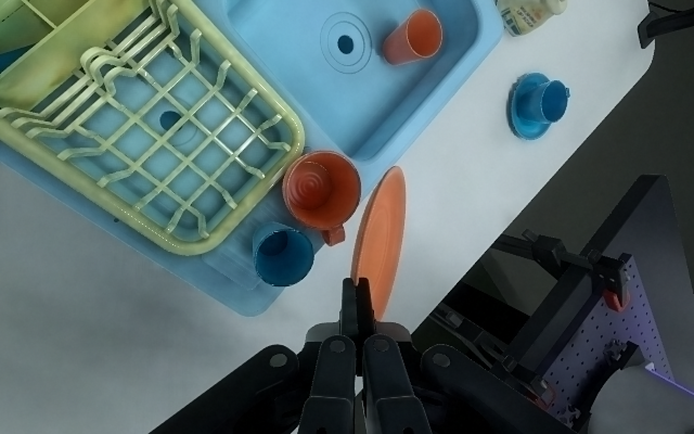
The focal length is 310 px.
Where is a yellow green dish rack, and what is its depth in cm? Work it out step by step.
Location: (46, 71)
Edge pixels: (76, 189), (197, 7)
Span in the image = sqrt((197 - 76)^2 + (189 - 7)^2) = 219 px
Real span: about 14.2 cm
Depth = focal length * real span / span in the image = 310 * 14.2 / 219 = 20.1 cm
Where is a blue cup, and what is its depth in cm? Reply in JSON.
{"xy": [549, 93], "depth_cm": 46.5}
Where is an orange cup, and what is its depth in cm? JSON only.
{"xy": [311, 189], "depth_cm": 26.0}
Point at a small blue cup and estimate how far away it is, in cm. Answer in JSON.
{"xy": [279, 255], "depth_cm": 25.5}
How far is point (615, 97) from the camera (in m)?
0.570
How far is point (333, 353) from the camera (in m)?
0.097
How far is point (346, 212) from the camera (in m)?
0.241
